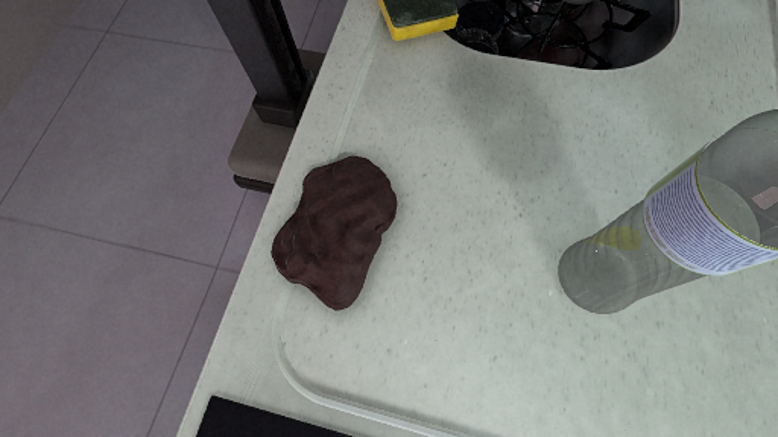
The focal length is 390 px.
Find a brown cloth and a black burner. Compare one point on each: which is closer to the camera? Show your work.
Brown cloth: at (310, 255), depth: about 34.3 cm
Black burner: at (482, 35), depth: about 57.8 cm
Compare the depths: 34.3 < 57.8
Closer to the camera: brown cloth
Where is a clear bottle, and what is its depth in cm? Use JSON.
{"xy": [670, 246], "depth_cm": 20.3}
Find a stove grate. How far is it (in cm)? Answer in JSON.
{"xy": [634, 23], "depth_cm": 53.3}
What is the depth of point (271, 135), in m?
1.149
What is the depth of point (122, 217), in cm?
129.4
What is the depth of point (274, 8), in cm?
88.7
